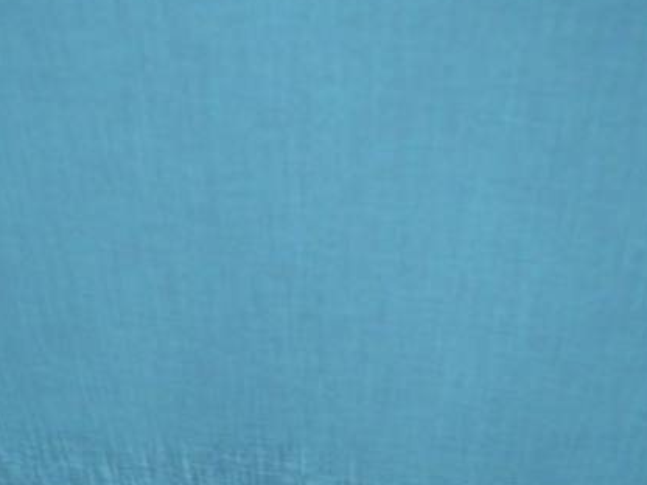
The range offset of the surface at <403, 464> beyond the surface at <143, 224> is 39 millimetres.
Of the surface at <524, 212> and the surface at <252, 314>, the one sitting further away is the surface at <252, 314>.
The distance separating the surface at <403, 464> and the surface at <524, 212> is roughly 122 millimetres.
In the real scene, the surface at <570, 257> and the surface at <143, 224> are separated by 143 millimetres, point to point.
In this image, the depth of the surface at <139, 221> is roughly 228 millimetres.
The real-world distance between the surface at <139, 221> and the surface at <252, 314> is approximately 52 millimetres.
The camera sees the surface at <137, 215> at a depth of 227 millimetres.
